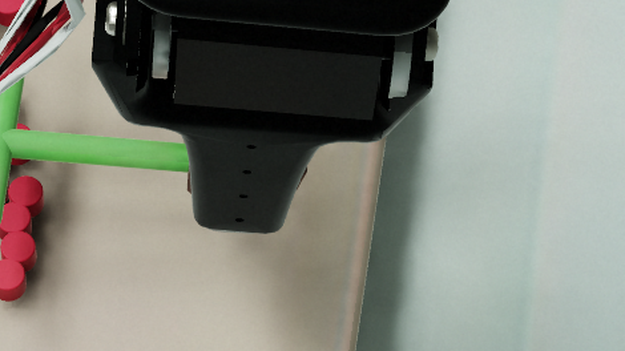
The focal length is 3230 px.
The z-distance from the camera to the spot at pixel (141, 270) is 55.3 centimetres.
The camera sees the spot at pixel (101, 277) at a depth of 55.2 centimetres.
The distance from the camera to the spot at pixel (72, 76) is 56.9 centimetres.
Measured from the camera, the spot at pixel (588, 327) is 57.0 centimetres away.
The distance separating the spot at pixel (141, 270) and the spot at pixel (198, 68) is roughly 10.7 centimetres.
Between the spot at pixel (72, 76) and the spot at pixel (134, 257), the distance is 3.7 centimetres.
